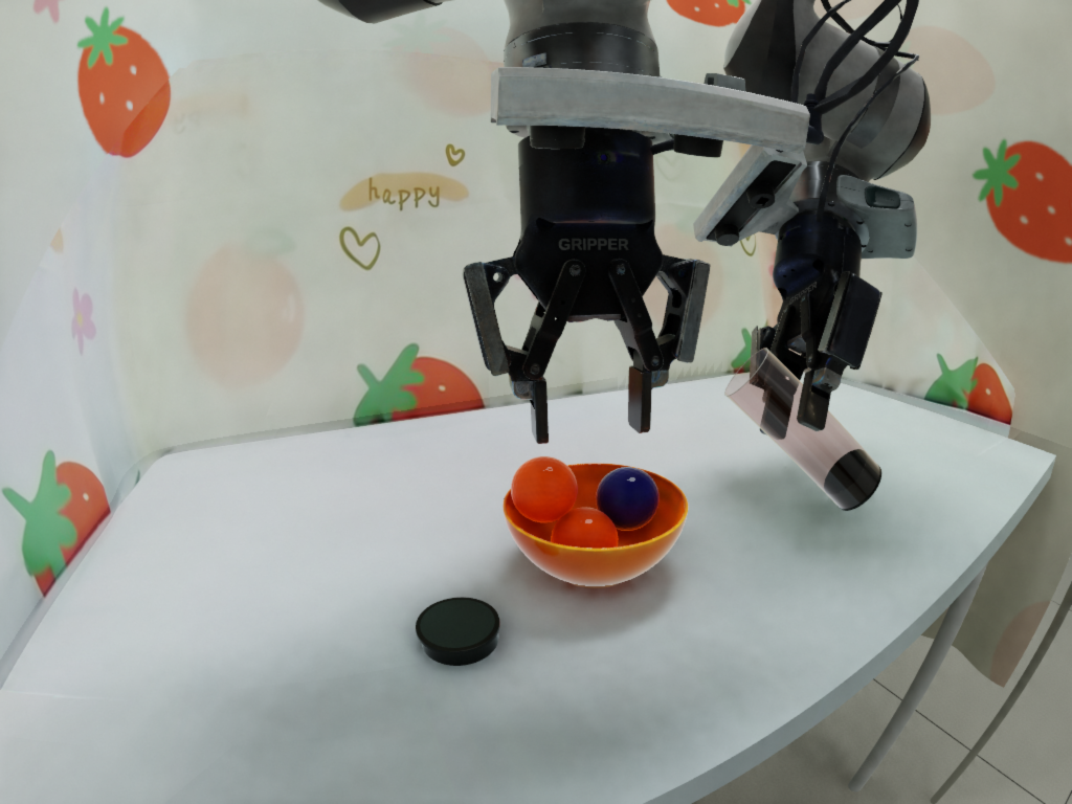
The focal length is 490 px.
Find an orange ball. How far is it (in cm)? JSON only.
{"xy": [551, 493], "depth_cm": 29.2}
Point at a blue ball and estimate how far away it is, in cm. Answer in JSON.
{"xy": [616, 496], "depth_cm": 30.3}
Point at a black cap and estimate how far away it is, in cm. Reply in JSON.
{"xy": [466, 640], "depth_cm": 23.5}
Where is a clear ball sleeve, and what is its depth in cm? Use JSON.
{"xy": [843, 462], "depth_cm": 30.0}
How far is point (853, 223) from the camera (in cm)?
32.9
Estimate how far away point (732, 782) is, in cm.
70.9
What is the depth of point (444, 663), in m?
0.23
